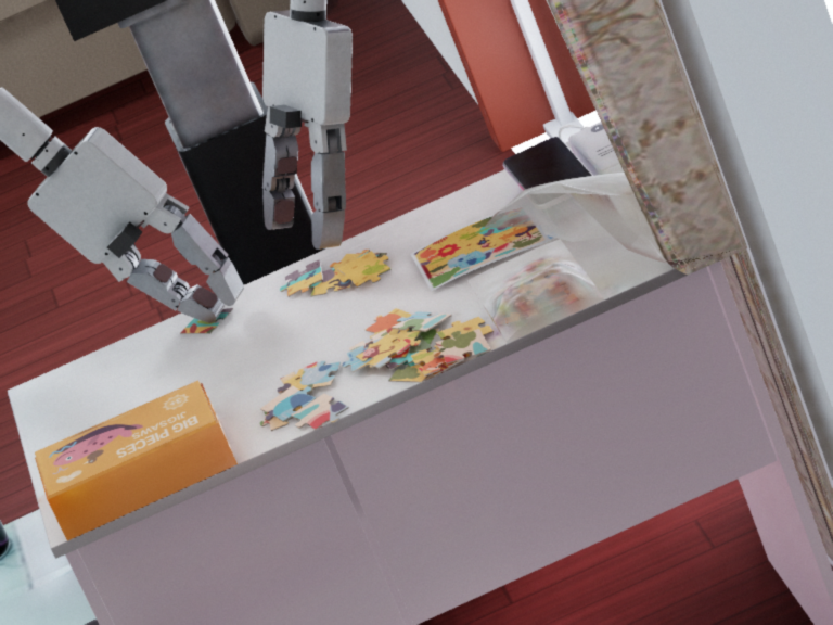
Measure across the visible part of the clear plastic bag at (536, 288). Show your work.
Actual span ≈ 13.0 cm
Endpoints: (487, 311), (582, 268)
Span in the image = √((582 − 487)² + (311 − 268)²) = 104 px
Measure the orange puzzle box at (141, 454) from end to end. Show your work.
Actual span ≈ 22.7 cm
Endpoints: (46, 498), (219, 420)
Span in the image = √((219 − 46)² + (498 − 420)²) = 190 px
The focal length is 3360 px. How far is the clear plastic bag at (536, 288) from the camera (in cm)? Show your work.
Distance from the camera = focal length × actual span / span in the image = 3360 × 13.0 / 104 = 420.0 cm
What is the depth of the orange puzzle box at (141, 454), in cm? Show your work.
Distance from the camera = focal length × actual span / span in the image = 3360 × 22.7 / 190 = 401.4 cm
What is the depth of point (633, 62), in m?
3.99
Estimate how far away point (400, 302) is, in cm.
429.4
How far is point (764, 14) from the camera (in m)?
3.93
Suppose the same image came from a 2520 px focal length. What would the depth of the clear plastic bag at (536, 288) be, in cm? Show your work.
Distance from the camera = focal length × actual span / span in the image = 2520 × 13.0 / 104 = 315.0 cm
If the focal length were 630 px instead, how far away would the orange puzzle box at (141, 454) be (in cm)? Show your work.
Distance from the camera = focal length × actual span / span in the image = 630 × 22.7 / 190 = 75.3 cm
